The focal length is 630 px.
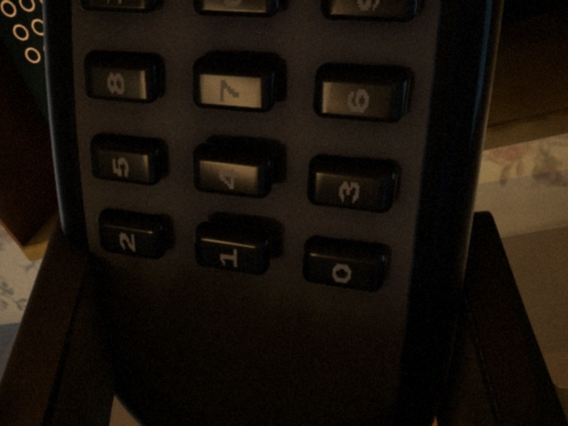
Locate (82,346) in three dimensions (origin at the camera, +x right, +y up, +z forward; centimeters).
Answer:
(-2.4, -1.6, 7.5)

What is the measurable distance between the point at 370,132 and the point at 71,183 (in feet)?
0.12

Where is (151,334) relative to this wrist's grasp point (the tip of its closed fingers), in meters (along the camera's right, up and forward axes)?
(-0.016, -0.011, -0.014)

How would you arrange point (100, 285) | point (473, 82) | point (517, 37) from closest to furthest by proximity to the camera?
point (473, 82) < point (100, 285) < point (517, 37)

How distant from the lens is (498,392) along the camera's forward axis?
66 mm

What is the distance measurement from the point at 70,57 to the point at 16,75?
0.22m

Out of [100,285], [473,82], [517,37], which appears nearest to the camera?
[473,82]

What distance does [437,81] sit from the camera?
59 mm

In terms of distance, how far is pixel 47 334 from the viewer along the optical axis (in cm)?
7.0

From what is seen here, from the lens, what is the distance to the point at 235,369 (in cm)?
8.3

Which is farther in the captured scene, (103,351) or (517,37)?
(517,37)

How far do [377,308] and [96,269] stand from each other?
3.6 cm

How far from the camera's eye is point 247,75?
61 mm

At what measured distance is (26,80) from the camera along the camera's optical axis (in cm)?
24.7

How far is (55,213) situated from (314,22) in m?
0.24

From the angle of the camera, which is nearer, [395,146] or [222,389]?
[395,146]

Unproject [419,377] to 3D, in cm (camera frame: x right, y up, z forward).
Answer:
(1.6, -2.0, 7.5)

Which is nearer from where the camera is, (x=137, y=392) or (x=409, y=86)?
(x=409, y=86)

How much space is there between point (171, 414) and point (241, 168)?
44 millimetres

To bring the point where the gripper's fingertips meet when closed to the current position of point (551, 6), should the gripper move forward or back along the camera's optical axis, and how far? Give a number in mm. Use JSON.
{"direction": "forward", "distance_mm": 116}

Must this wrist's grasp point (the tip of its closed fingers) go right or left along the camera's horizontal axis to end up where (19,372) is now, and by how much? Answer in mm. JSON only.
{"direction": "left", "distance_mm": 27}

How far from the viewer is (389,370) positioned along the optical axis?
0.247ft

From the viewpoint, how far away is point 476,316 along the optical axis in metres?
0.07

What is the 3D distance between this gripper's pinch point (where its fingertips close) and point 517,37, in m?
0.18

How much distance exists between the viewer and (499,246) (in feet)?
0.27

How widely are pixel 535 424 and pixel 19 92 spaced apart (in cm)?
25.9

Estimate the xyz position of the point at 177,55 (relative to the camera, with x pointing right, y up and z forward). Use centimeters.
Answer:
(-1.1, 1.6, 6.4)
